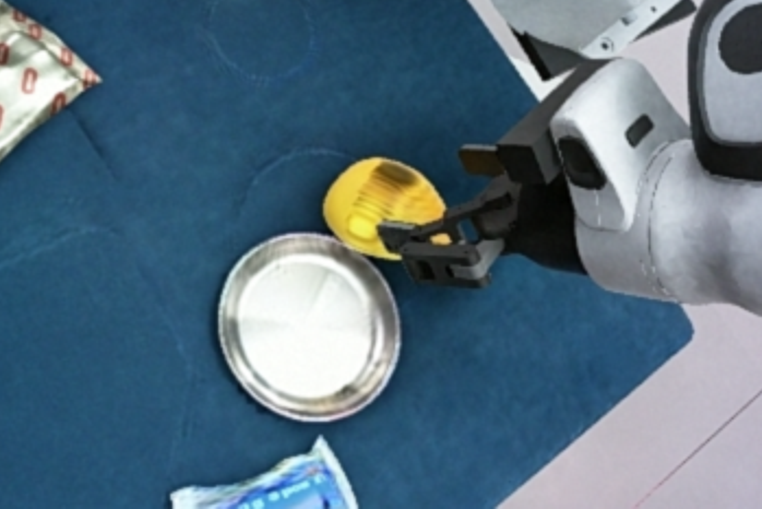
How about the silver metal plate, does it exceed 6 centimetres across? Reply YES or NO.
YES.
What's the range from the camera to the silver metal plate? Round it.
70 centimetres.
